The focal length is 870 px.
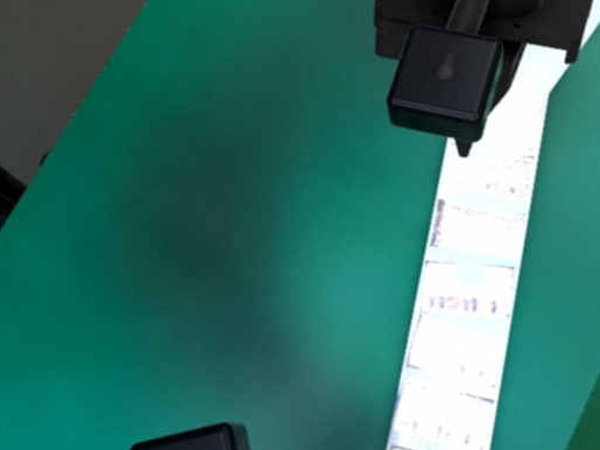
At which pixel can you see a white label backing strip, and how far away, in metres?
(530, 81), 0.599 metres

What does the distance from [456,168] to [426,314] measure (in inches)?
4.01

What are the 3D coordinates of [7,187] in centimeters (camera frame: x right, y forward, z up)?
(-29.9, 90.1, 3.9)

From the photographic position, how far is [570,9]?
422 millimetres

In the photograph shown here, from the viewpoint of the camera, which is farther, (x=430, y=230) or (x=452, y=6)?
(x=430, y=230)

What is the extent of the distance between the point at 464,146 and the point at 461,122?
13.0cm

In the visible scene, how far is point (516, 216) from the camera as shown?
570 mm

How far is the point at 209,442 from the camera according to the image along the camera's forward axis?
319 mm

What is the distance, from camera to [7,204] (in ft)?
3.082

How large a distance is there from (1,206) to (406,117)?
667 mm

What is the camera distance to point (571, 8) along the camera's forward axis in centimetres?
42.3

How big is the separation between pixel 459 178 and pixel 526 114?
0.065 metres

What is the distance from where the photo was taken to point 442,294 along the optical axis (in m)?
0.561

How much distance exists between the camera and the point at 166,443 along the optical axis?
12.71 inches

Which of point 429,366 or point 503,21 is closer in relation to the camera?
point 503,21

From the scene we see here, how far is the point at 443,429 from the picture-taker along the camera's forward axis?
53.6 cm

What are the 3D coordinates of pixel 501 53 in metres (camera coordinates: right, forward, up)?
(0.086, 0.368, 0.073)
